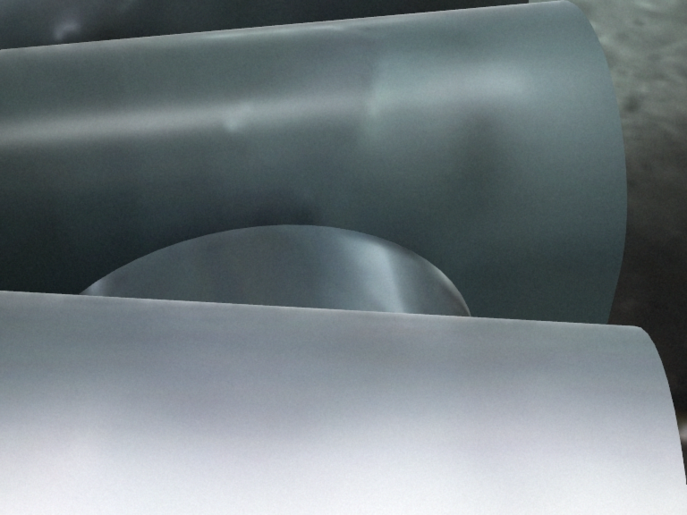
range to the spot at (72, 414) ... 222 mm
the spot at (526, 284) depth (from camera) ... 636 mm
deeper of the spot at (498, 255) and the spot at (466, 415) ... the spot at (498, 255)
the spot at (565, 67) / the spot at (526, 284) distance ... 82 mm
